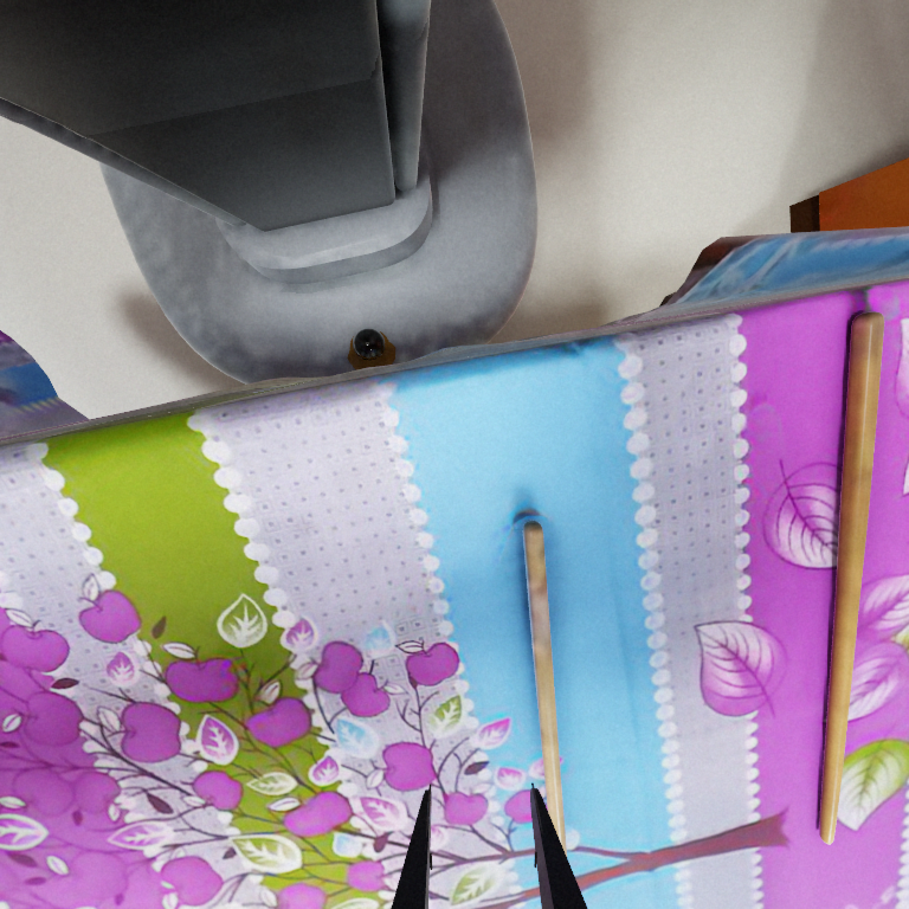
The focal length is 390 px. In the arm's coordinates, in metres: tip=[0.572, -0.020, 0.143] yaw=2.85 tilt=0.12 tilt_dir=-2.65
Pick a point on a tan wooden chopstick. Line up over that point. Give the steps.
Tan wooden chopstick: pixel (545, 678)
Spot straight below the gripper: (457, 632)
Error right in the image ≈ 0.031 m
Error up in the image ≈ -0.015 m
Image right, in the arm's axes = (cos(yaw), sin(yaw)) = (cos(2.85), sin(2.85)) = (-0.958, 0.287)
Image up, in the arm's axes = (-sin(yaw), cos(yaw)) = (-0.287, -0.958)
Move = error right × image right + error up × image up = 0.031 × (-0.958, 0.287) + (-0.015) × (-0.287, -0.958) = (-0.025, 0.023) m
New position = tip + move = (0.572, -0.020) + (-0.025, 0.023) = (0.547, 0.003) m
Length of the move = √((-0.025)² + 0.023²) = 0.034 m
Lined up already (within 0.02 m)? 0.034 ≥ 0.02, so no
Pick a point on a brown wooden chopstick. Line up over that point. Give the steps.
Brown wooden chopstick: pixel (858, 516)
Spot straight below the gripper: (457, 632)
Error right in the image ≈ 0.140 m
Error up in the image ≈ 0.045 m
Image right, in the arm's axes = (cos(yaw), sin(yaw)) = (cos(2.85), sin(2.85)) = (-0.958, 0.287)
Image up, in the arm's axes = (-sin(yaw), cos(yaw)) = (-0.287, -0.958)
Move = error right × image right + error up × image up = 0.140 × (-0.958, 0.287) + 0.045 × (-0.287, -0.958) = (-0.147, -0.003) m
New position = tip + move = (0.572, -0.020) + (-0.147, -0.003) = (0.425, -0.023) m
Length of the move = √((-0.147)² + (-0.003)²) = 0.147 m
Lined up already (within 0.02 m)? 0.147 ≥ 0.02, so no
